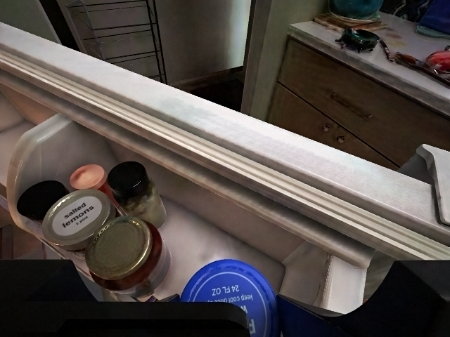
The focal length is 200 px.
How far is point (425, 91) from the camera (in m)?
0.577
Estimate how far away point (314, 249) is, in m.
0.205
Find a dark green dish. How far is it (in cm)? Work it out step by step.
Location: (358, 36)
Edges: (341, 36), (376, 45)
Apparent size = √((376 − 341)² + (45 − 36)²) = 36 px
True size ≈ 12.2 cm
Depth = focal length × true size ÷ apparent size = 200 × 12.2 ÷ 36 = 67.8 cm
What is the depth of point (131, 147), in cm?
21.5
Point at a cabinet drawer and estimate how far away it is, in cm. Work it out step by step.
Location: (399, 133)
Edges: (350, 131), (376, 81)
Apparent size = √((376 − 350)² + (131 − 81)²) = 56 px
True size ≈ 19.7 cm
Depth = focal length × true size ÷ apparent size = 200 × 19.7 ÷ 56 = 70.4 cm
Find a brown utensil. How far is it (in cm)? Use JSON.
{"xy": [410, 60], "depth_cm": 66.6}
